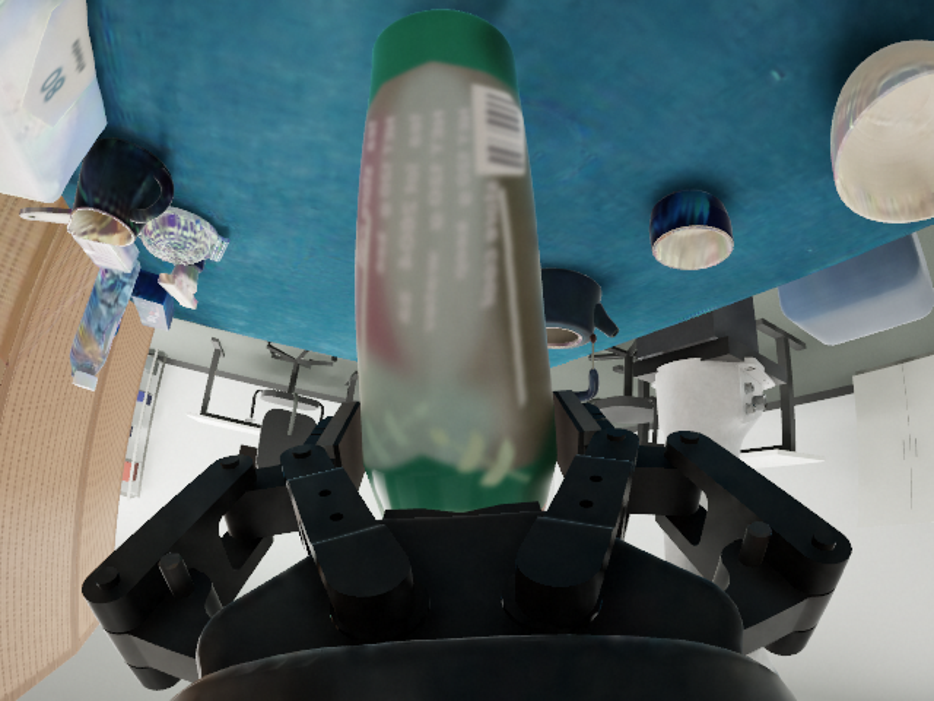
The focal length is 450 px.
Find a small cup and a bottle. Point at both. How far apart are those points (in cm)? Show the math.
Small cup: at (691, 222), depth ≈ 26.5 cm
Bottle: at (447, 189), depth ≈ 12.4 cm
Gap in the image plane ≈ 15.7 cm
Depth gap = 26.5 - 12.4 = 14.1 cm
Total distance = sqrt(gap in the image plane^2 + depth gap^2) = sqrt(15.7^2 + 14.1^2) = 21.1 cm
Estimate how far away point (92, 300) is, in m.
0.429
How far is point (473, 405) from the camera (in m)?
0.117
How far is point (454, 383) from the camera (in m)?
0.117
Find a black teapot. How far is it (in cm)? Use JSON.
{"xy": [571, 292], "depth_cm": 41.1}
